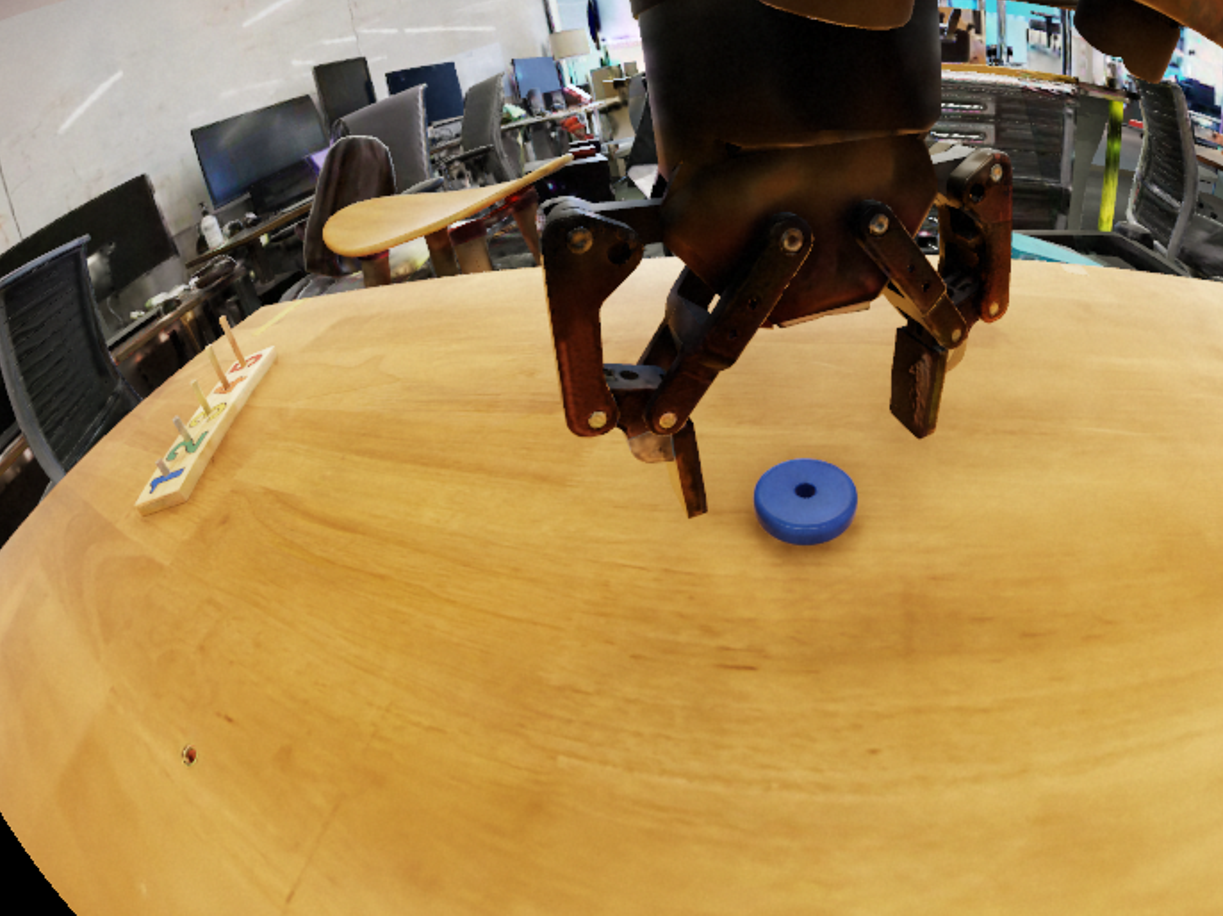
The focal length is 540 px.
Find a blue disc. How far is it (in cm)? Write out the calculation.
Position in the image: (787, 490)
Edge pixels: (752, 501), (857, 501)
Size in the image = 857 - 752 = 105 px
Physical size ≈ 3.8 cm
Distance = focal length · physical size / size in the image = 540 · 3.8 / 105 = 19.5 cm
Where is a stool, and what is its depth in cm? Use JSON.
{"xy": [414, 220], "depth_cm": 67.4}
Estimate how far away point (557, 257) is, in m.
0.114
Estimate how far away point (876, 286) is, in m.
0.143
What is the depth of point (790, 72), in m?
0.086
